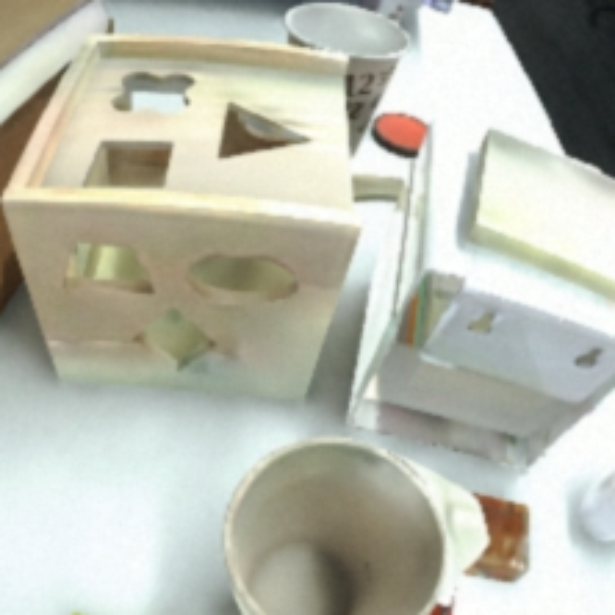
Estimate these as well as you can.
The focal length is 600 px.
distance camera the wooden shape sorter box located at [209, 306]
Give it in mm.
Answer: 275 mm.
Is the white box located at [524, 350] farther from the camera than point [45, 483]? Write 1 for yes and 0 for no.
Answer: 0
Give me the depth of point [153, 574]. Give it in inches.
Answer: 10.6 in.
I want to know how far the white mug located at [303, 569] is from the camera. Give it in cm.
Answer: 28.1 cm.
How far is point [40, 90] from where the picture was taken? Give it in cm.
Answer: 31.0 cm.
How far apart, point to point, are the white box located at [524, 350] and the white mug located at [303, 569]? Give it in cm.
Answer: 15.2 cm.
